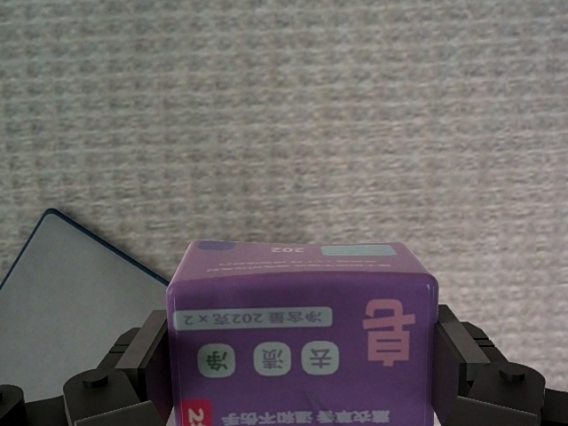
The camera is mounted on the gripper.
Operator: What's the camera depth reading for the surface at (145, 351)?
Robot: approximately 0.122 meters
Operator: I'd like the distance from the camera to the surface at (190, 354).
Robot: approximately 0.135 meters
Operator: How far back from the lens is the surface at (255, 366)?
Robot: approximately 0.136 meters
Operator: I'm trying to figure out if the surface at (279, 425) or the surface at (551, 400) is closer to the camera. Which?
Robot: the surface at (551, 400)
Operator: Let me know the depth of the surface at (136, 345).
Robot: approximately 0.125 meters
